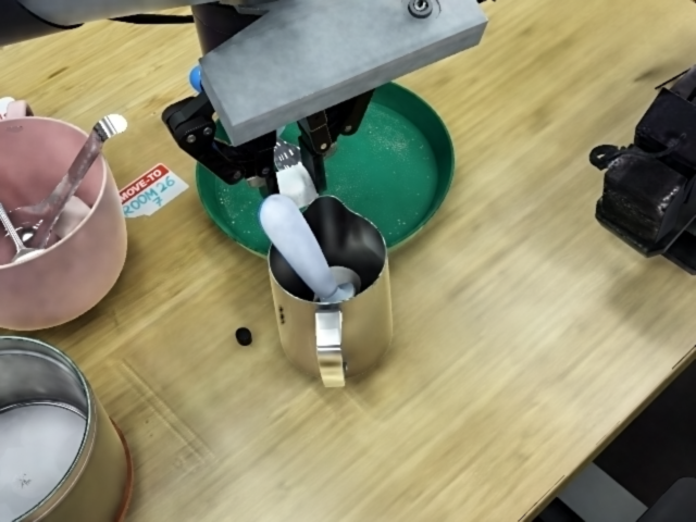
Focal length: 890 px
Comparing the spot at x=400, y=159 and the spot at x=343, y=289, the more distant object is the spot at x=400, y=159.
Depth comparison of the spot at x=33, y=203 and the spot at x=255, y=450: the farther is the spot at x=33, y=203.
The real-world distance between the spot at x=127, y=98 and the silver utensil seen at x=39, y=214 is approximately 15.5 cm.
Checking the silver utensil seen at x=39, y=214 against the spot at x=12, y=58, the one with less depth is the silver utensil seen at x=39, y=214.
